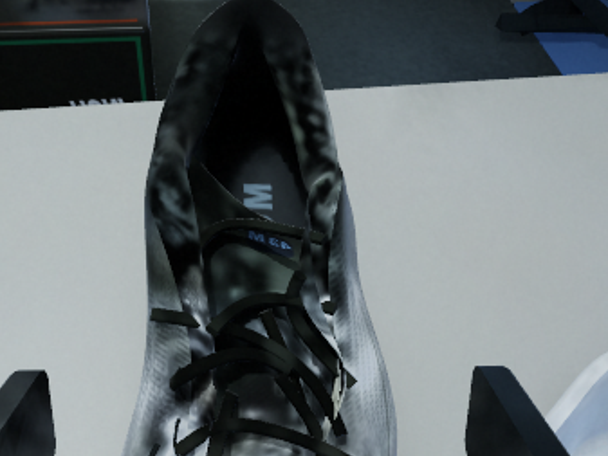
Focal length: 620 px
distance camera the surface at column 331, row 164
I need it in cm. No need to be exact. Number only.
24
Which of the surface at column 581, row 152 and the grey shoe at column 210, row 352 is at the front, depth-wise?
grey shoe at column 210, row 352
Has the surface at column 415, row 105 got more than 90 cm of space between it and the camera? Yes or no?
no
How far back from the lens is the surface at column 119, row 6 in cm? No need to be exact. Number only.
101
